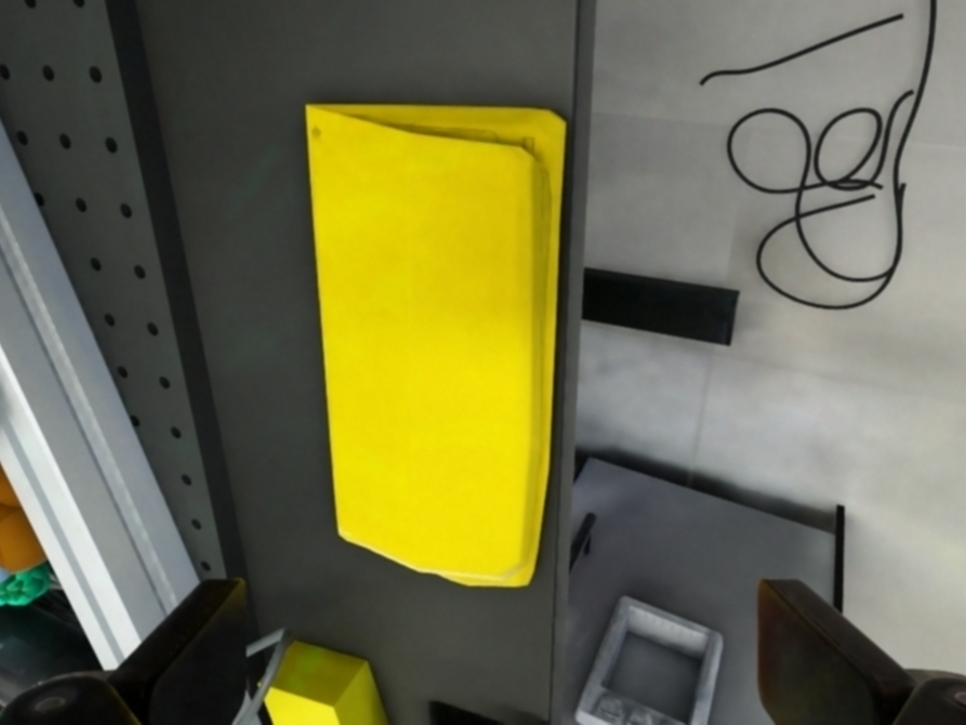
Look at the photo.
the yellow cloth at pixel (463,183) distance from fingertips: 12 cm.
the spot at pixel (294,119) distance from fingertips: 18 cm.
the spot at pixel (429,149) distance from fingertips: 13 cm.
the spot at pixel (341,675) distance from fingertips: 24 cm.
